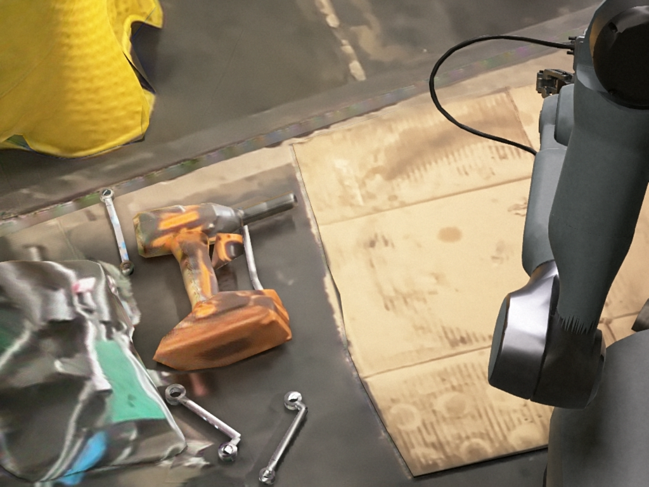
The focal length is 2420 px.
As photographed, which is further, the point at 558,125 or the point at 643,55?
the point at 558,125

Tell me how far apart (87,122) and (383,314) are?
596 millimetres

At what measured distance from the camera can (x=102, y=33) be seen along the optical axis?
3.42m

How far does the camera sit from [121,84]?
11.297ft

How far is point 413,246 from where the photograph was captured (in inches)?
124.91

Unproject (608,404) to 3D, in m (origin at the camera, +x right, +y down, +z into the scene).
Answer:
(0.316, 0.179, 2.689)

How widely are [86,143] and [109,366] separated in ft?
1.66

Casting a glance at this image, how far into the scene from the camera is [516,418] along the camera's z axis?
2.99m

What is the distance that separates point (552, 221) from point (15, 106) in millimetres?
1150

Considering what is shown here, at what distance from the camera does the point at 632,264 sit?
10.300 ft

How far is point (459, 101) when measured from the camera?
3335mm

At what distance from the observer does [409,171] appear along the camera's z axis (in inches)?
128.22

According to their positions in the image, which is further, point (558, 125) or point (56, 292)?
point (56, 292)

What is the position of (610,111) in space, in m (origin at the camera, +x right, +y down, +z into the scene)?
(0.280, -0.129, 2.364)

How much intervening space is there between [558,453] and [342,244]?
596mm

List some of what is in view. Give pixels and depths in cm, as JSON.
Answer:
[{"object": "silver ring spanner", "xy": [271, 478], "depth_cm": 294.0}]

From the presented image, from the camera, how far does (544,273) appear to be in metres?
2.55

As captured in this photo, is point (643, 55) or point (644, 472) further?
point (644, 472)
